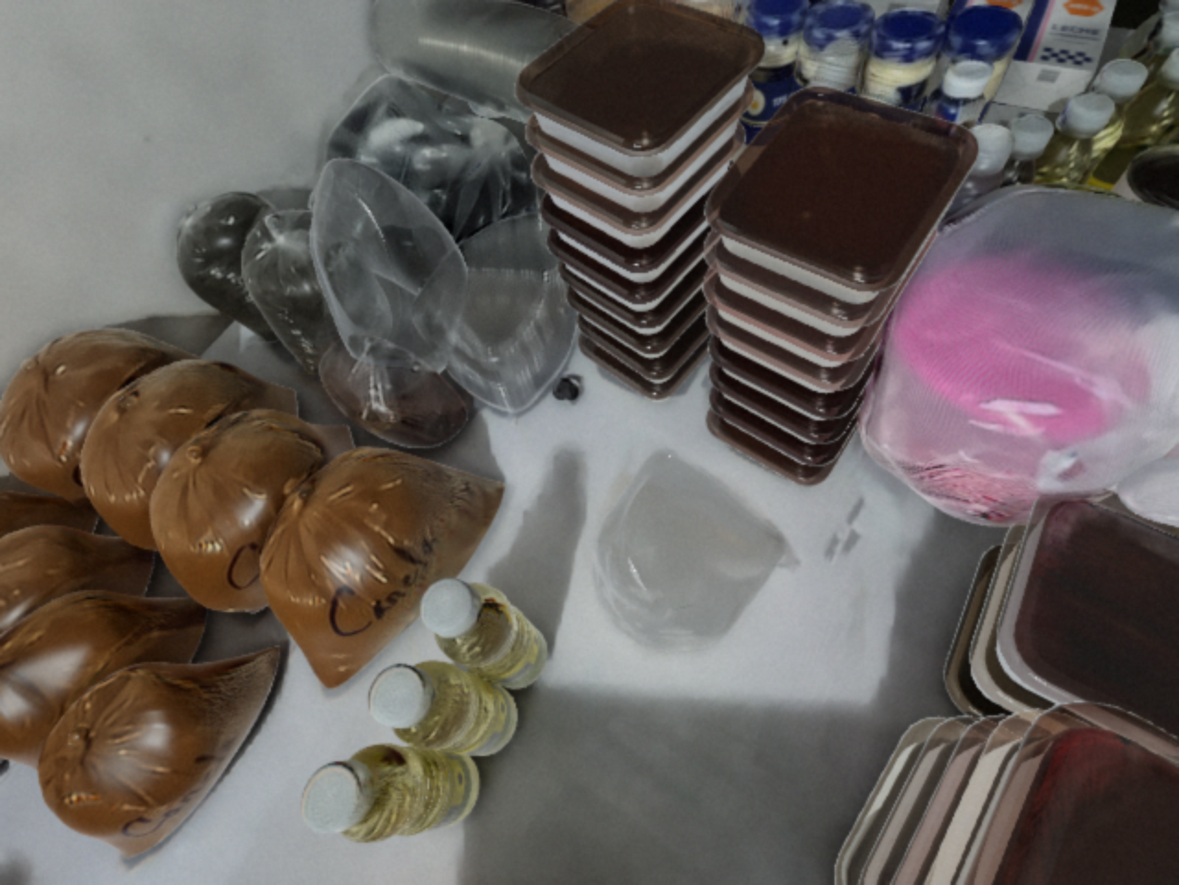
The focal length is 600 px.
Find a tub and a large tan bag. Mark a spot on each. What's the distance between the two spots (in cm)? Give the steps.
Tub: pixel (621, 56), depth ≈ 35.3 cm
Large tan bag: pixel (227, 504), depth ≈ 42.8 cm
Difference in the image plane ≈ 39.0 cm
Depth difference = 42.8 - 35.3 = 7.5 cm
Total distance = sqrt(difference in the image plane^2 + depth difference^2) = sqrt(39.0^2 + 7.5^2) = 39.7 cm
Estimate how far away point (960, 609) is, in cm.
44.0
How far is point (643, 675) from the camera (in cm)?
44.8
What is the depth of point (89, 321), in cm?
56.1
